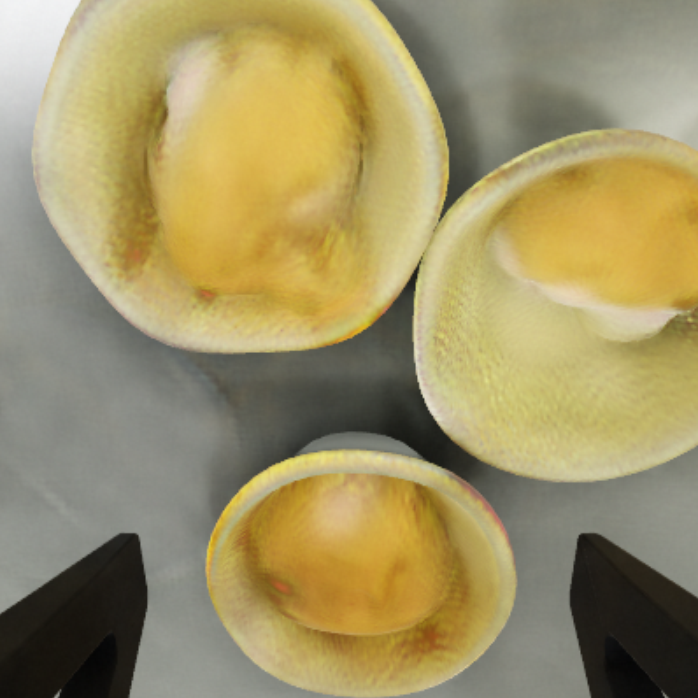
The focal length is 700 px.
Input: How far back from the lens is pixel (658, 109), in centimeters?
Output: 10.7cm
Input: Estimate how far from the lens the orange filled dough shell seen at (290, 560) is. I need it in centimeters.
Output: 12.0cm
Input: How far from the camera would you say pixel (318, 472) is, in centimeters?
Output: 10.5cm
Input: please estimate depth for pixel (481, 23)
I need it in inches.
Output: 4.0in
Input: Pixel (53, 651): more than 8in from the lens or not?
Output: No
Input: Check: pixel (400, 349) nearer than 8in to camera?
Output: Yes
